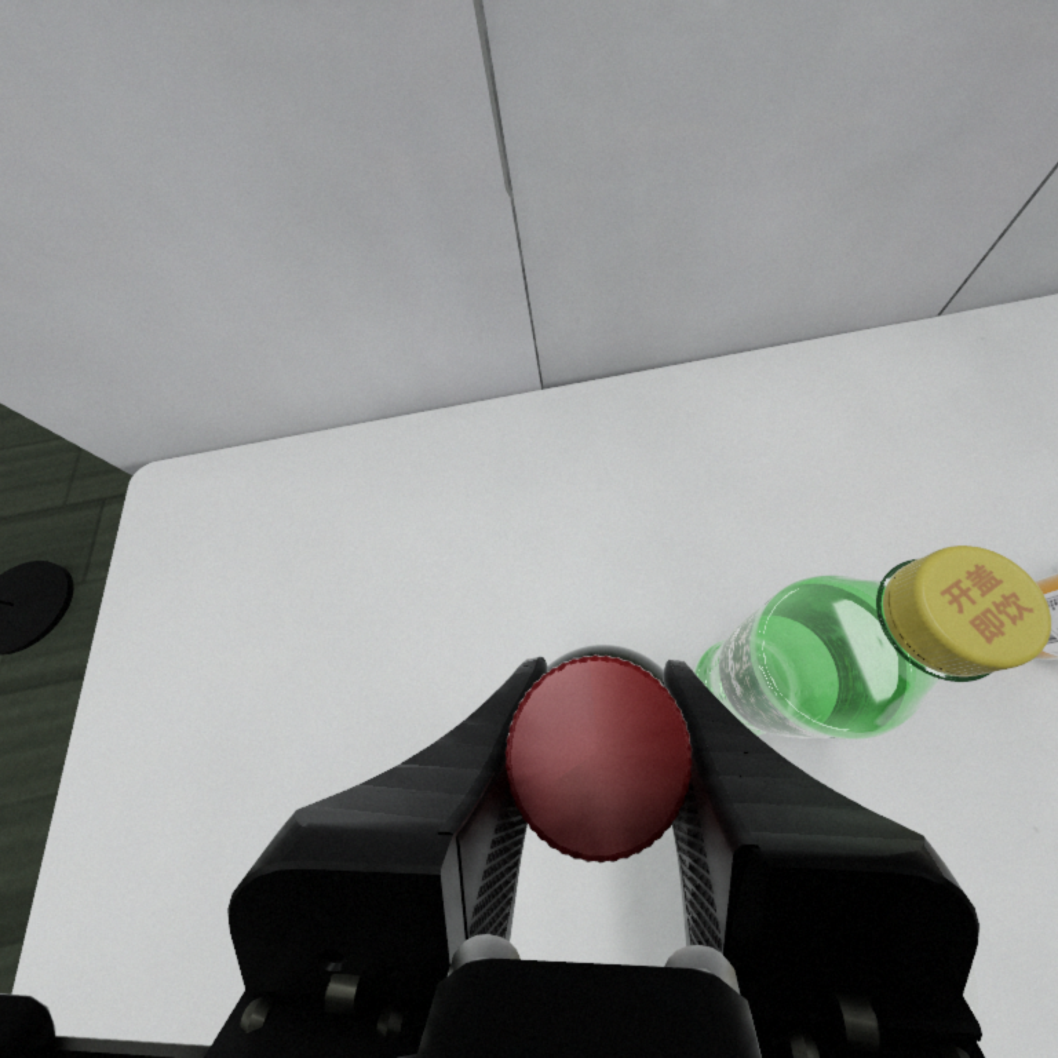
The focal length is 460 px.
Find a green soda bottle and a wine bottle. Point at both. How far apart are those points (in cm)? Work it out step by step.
Green soda bottle: pixel (796, 661), depth ≈ 16.2 cm
Wine bottle: pixel (590, 769), depth ≈ 7.0 cm
Offset across the image ≈ 7.4 cm
Depth offset = 16.2 - 7.0 = 9.2 cm
Distance = √(offset across the image² + depth offset²) = √(7.4² + 9.2²) = 11.8 cm
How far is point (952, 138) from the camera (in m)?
0.312
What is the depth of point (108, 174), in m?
0.240
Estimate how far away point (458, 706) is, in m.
0.336
